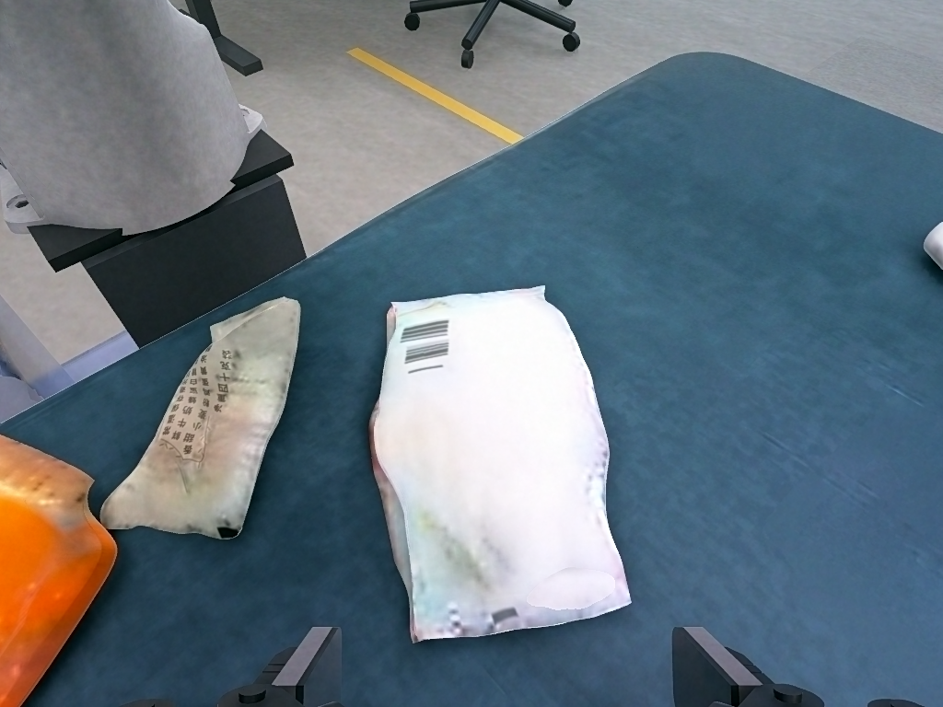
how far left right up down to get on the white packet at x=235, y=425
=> 116 mm to the left and 57 mm up in the gripper's frame.
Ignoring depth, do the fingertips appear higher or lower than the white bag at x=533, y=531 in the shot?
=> The fingertips are lower in the shot.
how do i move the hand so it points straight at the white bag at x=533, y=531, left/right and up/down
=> That's 16 mm to the right and 16 mm up.
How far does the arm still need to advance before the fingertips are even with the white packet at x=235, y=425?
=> 115 mm ahead.
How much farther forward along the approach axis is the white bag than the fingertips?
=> 86 mm in the pointing direction.
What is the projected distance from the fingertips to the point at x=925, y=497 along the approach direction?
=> 107 mm more.
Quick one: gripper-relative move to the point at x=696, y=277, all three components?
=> Head 123 mm to the right, 141 mm up and 190 mm forward.
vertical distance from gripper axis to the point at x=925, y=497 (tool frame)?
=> That's 26 mm up, gripper frame.
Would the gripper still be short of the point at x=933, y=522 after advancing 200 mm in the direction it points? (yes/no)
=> no
